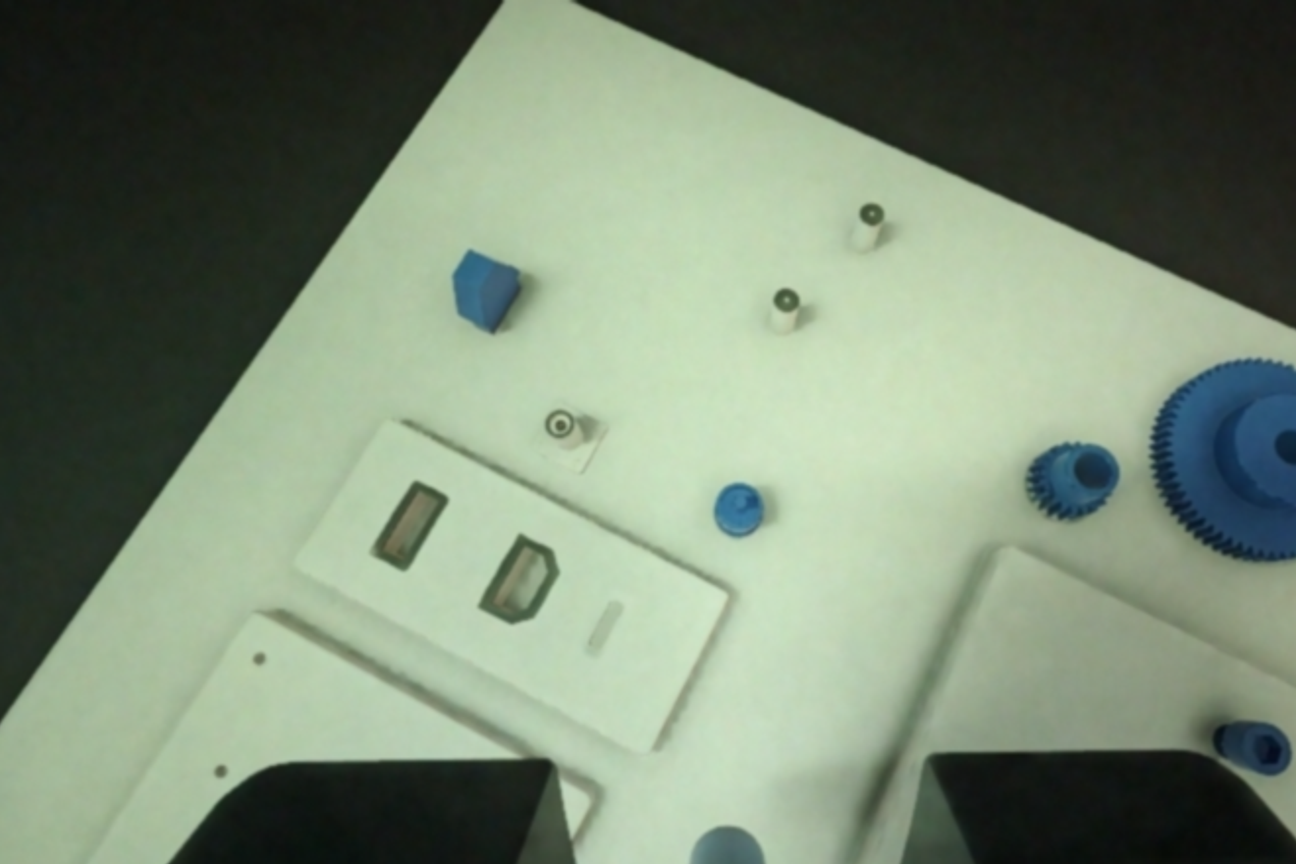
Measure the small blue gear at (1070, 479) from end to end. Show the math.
True size ≈ 2.6 cm
Edge pixels: (1033, 492), (1116, 464)
Apparent size = sqrt((1116 - 1033)^2 + (492 - 464)^2) = 88 px
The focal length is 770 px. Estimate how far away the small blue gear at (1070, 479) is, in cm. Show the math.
Distance from the camera = focal length * true size / apparent size = 770 * 2.6 / 88 = 22.8 cm
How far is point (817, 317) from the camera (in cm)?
24.9
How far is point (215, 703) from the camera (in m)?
0.211
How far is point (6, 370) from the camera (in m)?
0.248
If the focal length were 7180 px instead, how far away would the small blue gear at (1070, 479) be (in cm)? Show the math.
Distance from the camera = focal length * true size / apparent size = 7180 * 2.6 / 88 = 212.1 cm
